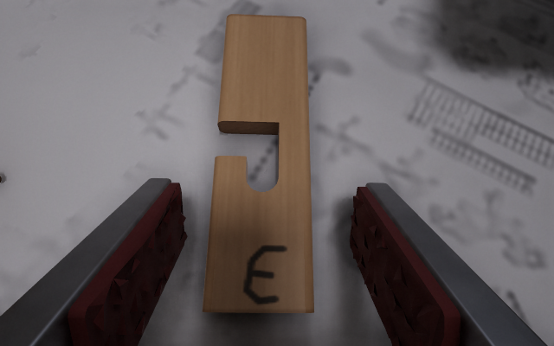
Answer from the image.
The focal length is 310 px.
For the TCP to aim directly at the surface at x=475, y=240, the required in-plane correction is 6.1 cm right and 1.4 cm down.
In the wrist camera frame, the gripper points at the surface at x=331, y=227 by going down.
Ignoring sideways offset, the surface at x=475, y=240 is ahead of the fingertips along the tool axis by 0.9 cm.
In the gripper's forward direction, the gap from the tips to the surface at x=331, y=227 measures 1.1 cm.
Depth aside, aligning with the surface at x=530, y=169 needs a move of 8.4 cm right and 0.2 cm up.
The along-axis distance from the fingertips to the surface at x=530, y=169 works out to 2.4 cm.
